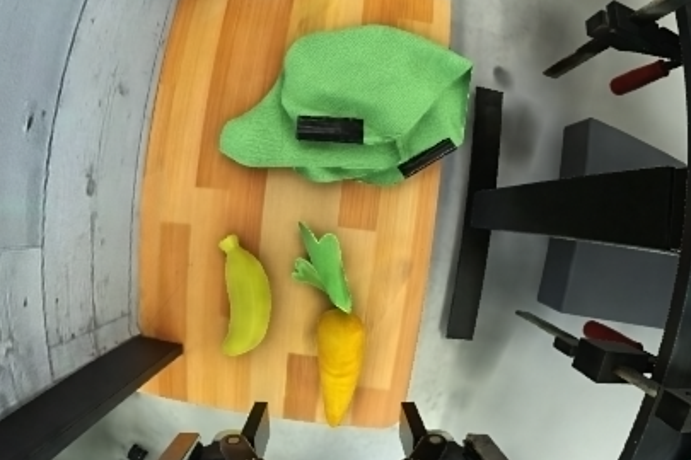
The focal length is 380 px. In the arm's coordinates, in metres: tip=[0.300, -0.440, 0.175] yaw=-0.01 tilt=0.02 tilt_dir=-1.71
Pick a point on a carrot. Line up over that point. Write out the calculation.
Carrot: pixel (335, 339)
Going straight down, the gripper lands at: (335, 363)
Gap right in the image ~ 0.001 m
Gap up in the image ~ 0.019 m
Image right, in the arm's axes = (cos(yaw), sin(yaw)) = (cos(-0.01), sin(-0.01)) = (1.000, -0.010)
Image up, in the arm's axes = (-sin(yaw), cos(yaw)) = (0.010, 1.000)
Move = gap right * image right + gap up * image up = 0.001 * (1.000, -0.010) + 0.019 * (0.010, 1.000) = (0.001, 0.019) m
Target = tip + move = (0.300, -0.440) + (0.001, 0.019) = (0.301, -0.421) m
Length of the move = sqrt(0.001**2 + 0.019**2) = 0.019 m
Lined up already (within 0.02 m)? 0.019 < 0.02, so yes
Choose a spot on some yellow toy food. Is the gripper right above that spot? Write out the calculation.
Yellow toy food: pixel (244, 333)
Going straight down, the gripper lands at: (335, 363)
Gap right in the image ~ -0.067 m
Gap up in the image ~ 0.020 m
Image right, in the arm's axes = (cos(yaw), sin(yaw)) = (cos(-0.01), sin(-0.01)) = (1.000, -0.010)
Image up, in the arm's axes = (-sin(yaw), cos(yaw)) = (0.010, 1.000)
Move = gap right * image right + gap up * image up = -0.067 * (1.000, -0.010) + 0.020 * (0.010, 1.000) = (-0.067, 0.021) m
Target = tip + move = (0.300, -0.440) + (-0.067, 0.021) = (0.233, -0.419) m
Length of the move = sqrt((-0.067)**2 + 0.021**2) = 0.070 m
Lined up (within 0.02 m)? 0.070 >= 0.02, so no
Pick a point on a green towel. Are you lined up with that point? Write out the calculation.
Green towel: pixel (355, 116)
Going straight down, the gripper lands at: (335, 363)
Gap right in the image ~ 0.016 m
Gap up in the image ~ 0.183 m
Image right, in the arm's axes = (cos(yaw), sin(yaw)) = (cos(-0.01), sin(-0.01)) = (1.000, -0.010)
Image up, in the arm's axes = (-sin(yaw), cos(yaw)) = (0.010, 1.000)
Move = gap right * image right + gap up * image up = 0.016 * (1.000, -0.010) + 0.183 * (0.010, 1.000) = (0.018, 0.183) m
Target = tip + move = (0.300, -0.440) + (0.018, 0.183) = (0.318, -0.257) m
Length of the move = sqrt(0.018**2 + 0.183**2) = 0.184 m
Lined up (within 0.02 m)? 0.184 >= 0.02, so no
